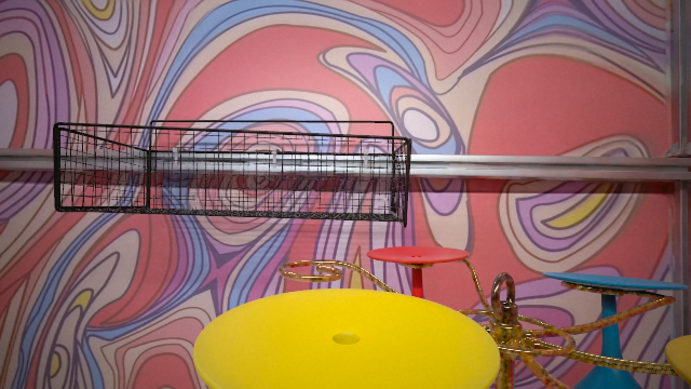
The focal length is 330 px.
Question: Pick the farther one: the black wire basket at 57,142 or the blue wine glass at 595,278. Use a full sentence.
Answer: Between the black wire basket at 57,142 and the blue wine glass at 595,278, the object deeper in the scene is the black wire basket.

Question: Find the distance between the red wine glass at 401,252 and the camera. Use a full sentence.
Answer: The depth of the red wine glass at 401,252 is 265 millimeters.

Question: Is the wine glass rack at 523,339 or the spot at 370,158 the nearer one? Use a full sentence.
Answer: Of the wine glass rack at 523,339 and the spot at 370,158, nearest the camera position is the wine glass rack at 523,339.

